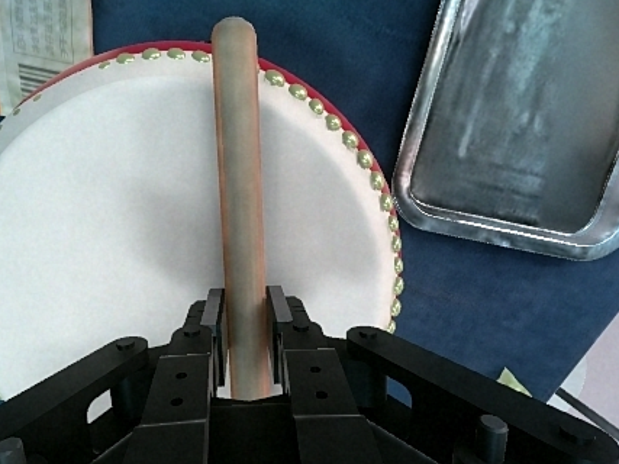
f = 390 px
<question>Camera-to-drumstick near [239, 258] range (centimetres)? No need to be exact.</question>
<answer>14 centimeters</answer>
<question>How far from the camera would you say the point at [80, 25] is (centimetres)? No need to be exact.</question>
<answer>23 centimeters</answer>
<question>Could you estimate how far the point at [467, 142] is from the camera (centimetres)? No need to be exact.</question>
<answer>30 centimeters</answer>
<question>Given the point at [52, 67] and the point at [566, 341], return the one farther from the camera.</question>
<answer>the point at [566, 341]</answer>
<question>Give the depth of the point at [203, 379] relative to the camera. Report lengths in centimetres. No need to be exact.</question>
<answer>8 centimeters</answer>
